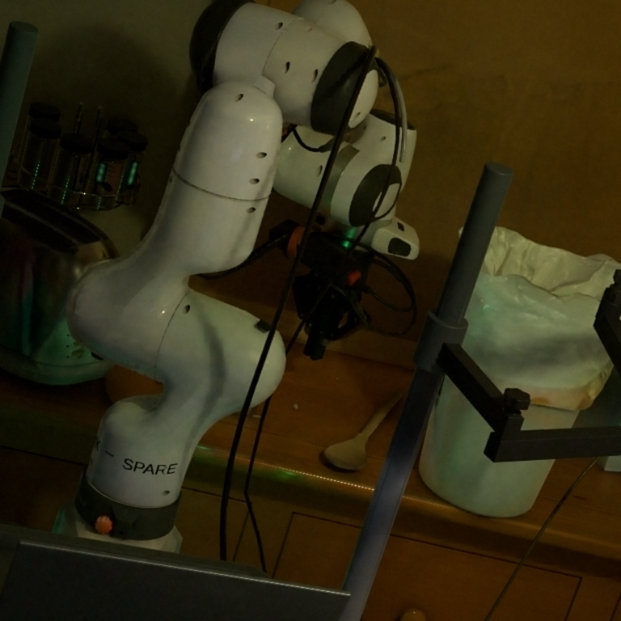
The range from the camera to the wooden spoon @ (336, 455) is 2.94 meters.
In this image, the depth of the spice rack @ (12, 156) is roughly 3.12 meters.
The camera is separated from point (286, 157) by 2.87 meters.
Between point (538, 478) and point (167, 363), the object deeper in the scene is point (538, 478).
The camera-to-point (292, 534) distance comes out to 3.01 meters.
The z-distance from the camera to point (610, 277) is 2.93 meters.
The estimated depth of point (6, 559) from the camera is 2.37 meters.
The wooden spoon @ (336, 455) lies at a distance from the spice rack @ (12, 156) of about 0.62 meters.
